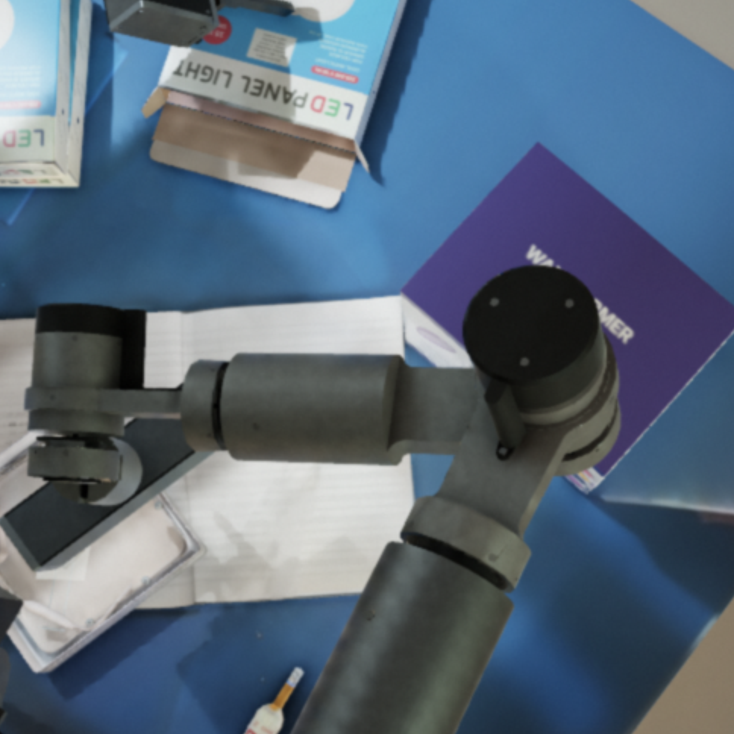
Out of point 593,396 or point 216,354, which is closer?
point 593,396

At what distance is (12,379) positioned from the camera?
3.993 ft

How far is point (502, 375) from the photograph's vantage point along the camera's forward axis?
0.645m

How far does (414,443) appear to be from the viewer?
74.9 centimetres

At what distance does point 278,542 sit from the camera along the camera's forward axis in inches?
46.40

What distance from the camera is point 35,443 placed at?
1.199 m

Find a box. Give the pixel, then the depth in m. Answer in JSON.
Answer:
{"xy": [75, 152], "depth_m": 1.243}

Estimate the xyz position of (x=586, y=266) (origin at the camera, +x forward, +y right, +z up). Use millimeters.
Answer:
(1050, 160, 74)

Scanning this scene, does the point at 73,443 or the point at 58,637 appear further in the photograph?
the point at 58,637

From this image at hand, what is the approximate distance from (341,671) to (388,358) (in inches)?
7.32

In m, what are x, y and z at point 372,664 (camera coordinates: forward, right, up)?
(0.627, 0.002, -0.130)

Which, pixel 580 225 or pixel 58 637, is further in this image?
pixel 58 637

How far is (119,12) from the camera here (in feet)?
3.586

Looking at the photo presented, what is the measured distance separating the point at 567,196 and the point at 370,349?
9.20 inches

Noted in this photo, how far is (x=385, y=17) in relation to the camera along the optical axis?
1232 millimetres

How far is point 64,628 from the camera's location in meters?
1.160

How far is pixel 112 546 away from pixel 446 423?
1.663ft

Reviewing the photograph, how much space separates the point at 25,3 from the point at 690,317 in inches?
24.24
